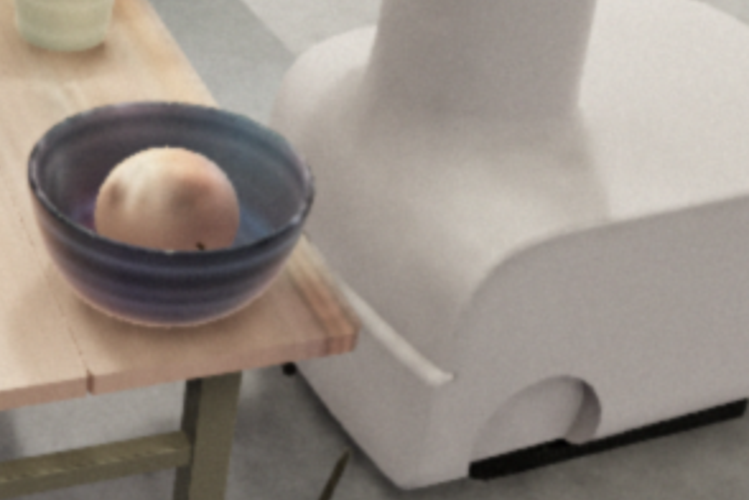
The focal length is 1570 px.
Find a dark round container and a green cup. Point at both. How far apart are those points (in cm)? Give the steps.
Dark round container: pixel (118, 133), depth ≈ 86.2 cm
Green cup: pixel (77, 3), depth ≈ 102.5 cm
Gap across the image ≈ 10.7 cm
Depth gap = 102.5 − 86.2 = 16.3 cm
Distance = √(gap across the image² + depth gap²) = √(10.7² + 16.3²) = 19.5 cm
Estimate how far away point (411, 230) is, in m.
1.27
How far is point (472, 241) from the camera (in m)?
1.23
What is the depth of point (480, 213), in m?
1.25
